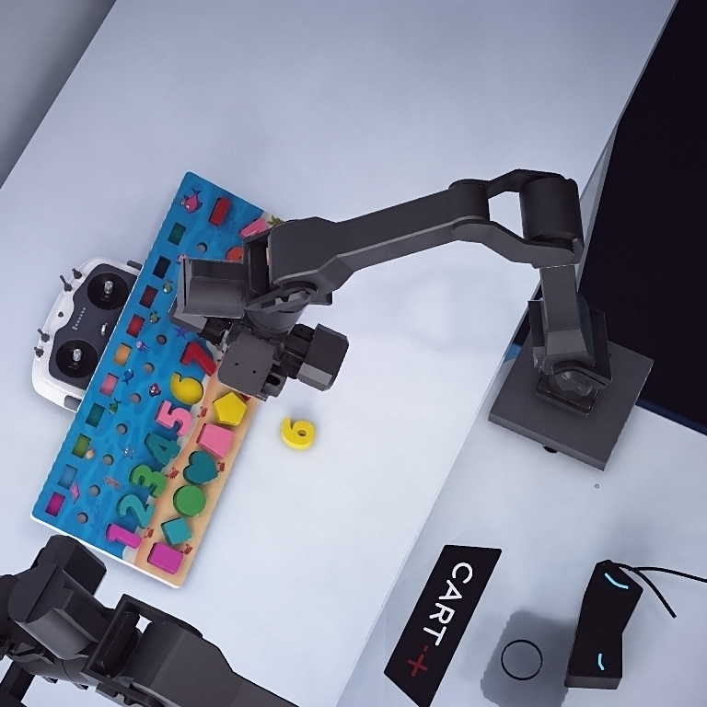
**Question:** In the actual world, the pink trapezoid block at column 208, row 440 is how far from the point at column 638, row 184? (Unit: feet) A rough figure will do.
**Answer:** Just about 4 feet.

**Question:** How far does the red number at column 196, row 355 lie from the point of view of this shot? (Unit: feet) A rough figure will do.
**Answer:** I'd say 8 feet.

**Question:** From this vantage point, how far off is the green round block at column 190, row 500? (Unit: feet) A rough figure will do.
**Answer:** The depth is 8 feet.

